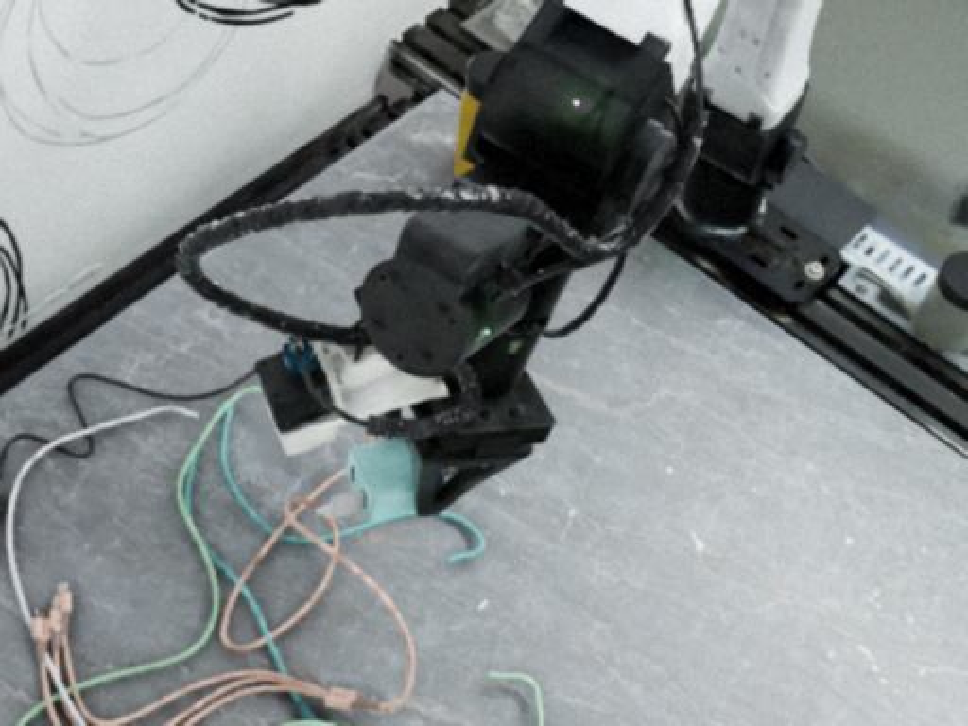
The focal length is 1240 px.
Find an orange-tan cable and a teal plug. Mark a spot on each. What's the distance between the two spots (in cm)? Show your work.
Orange-tan cable: pixel (337, 700), depth ~ 72.1 cm
Teal plug: pixel (371, 483), depth ~ 69.6 cm
Difference across the image ~ 13.0 cm
Depth difference = 72.1 - 69.6 = 2.5 cm
Total distance = sqrt(difference across the image**2 + depth difference**2) = sqrt(13.0**2 + 2.5**2) = 13.2 cm
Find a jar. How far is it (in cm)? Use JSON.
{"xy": [936, 318], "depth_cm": 90.0}
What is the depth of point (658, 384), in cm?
89.2
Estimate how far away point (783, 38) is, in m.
0.763
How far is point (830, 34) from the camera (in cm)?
111.4
